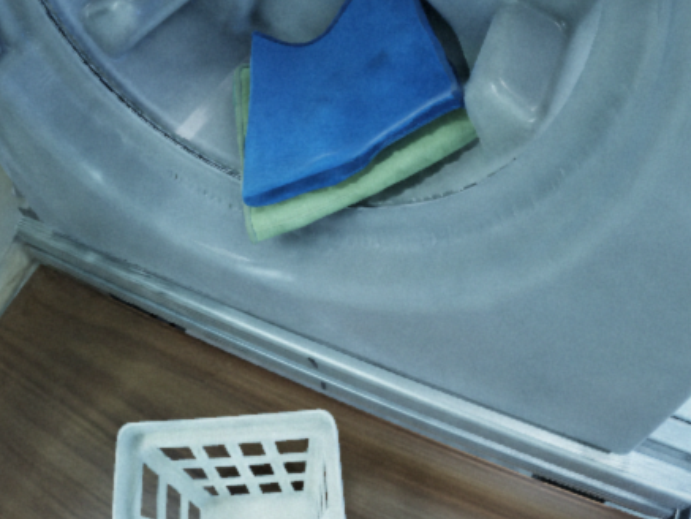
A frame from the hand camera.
When point x=459, y=282 and the blue cloth at x=404, y=83 are compared by camera distance, the farther is the blue cloth at x=404, y=83.
The distance from the camera to point x=71, y=298 exceeds that to point x=388, y=279 by fourteen centimetres.
The camera's distance to point x=279, y=383 comes out to thirty-one centimetres.
Point x=611, y=45 appears at a camera distance of twelve centimetres.
distance from point x=71, y=298 to the blue cloth at x=404, y=83 is roughly twenty-seven centimetres
